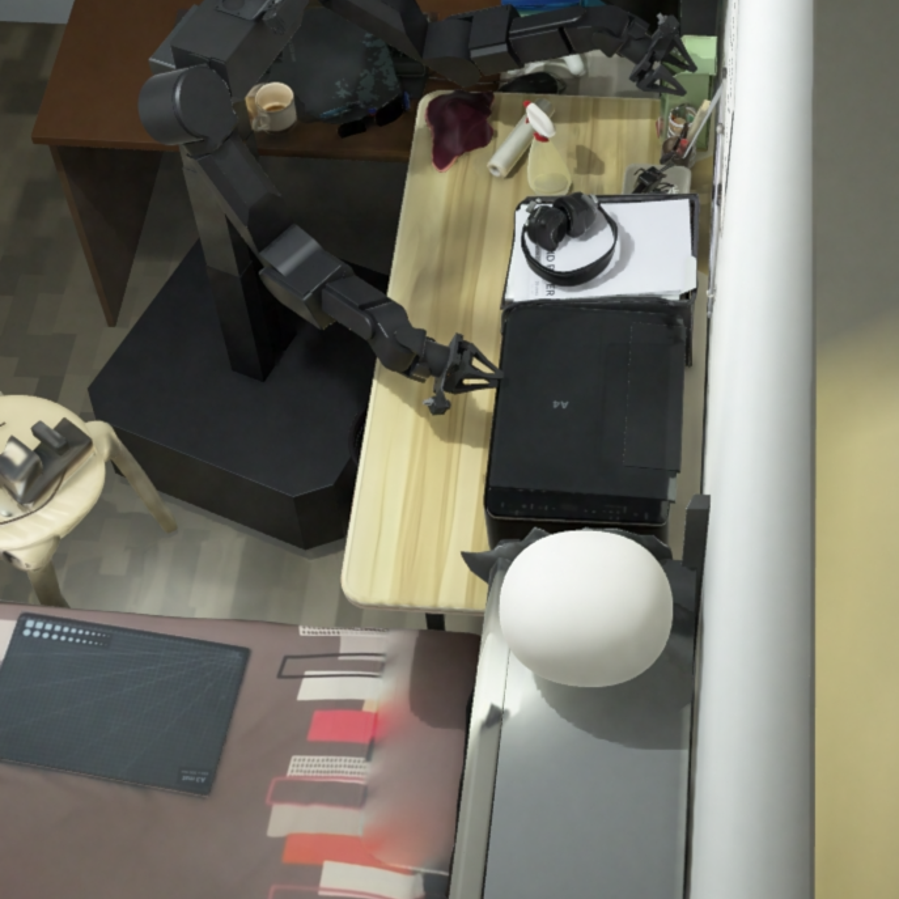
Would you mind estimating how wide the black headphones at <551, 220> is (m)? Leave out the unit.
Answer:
0.17
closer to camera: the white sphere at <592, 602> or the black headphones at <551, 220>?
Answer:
white sphere
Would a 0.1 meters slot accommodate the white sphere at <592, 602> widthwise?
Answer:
Nope
